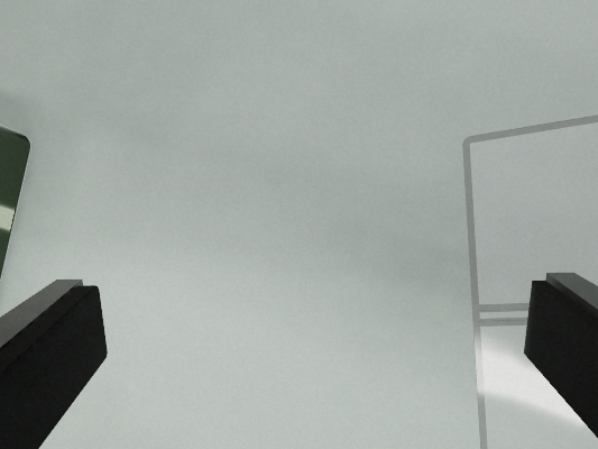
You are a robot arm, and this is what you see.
What's the depth of the spot at pixel x=545, y=360 in this frame in cm? Just the number.

7.6

how far away is the spot at pixel x=595, y=388 from the camera in this shot
(in cm) Just the number.

6.3

What's the z-distance of the spot at pixel x=62, y=283 from the camera in cm? Just the number.

8.1

Depth estimate for the spot at pixel x=569, y=369, please. (in cm) Just the number.

6.9

Find the depth of the spot at pixel x=49, y=410. (in cm) Just the number.

6.4

Distance of the spot at pixel x=578, y=337 from the lens in cm? Just the number.

6.7

What's the depth of the spot at pixel x=581, y=290 in this frame in cm? Just the number.

7.5

